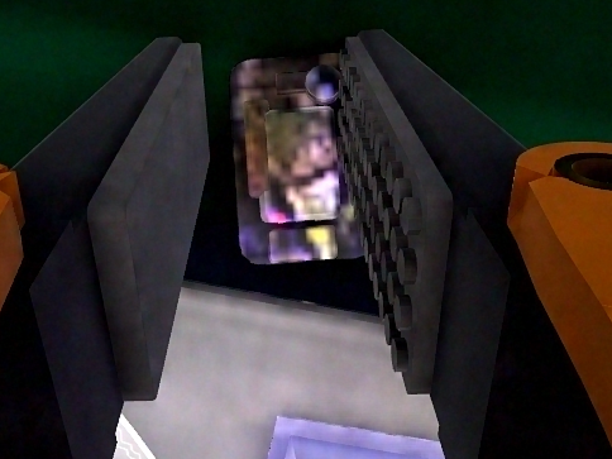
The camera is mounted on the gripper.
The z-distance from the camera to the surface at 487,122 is 6.3 centimeters.
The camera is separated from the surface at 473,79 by 12.9 centimeters.
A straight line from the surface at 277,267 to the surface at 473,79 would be 5.3 centimeters long.
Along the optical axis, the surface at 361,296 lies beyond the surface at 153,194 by 6.5 centimeters.
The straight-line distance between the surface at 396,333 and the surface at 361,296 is 6.3 centimeters.
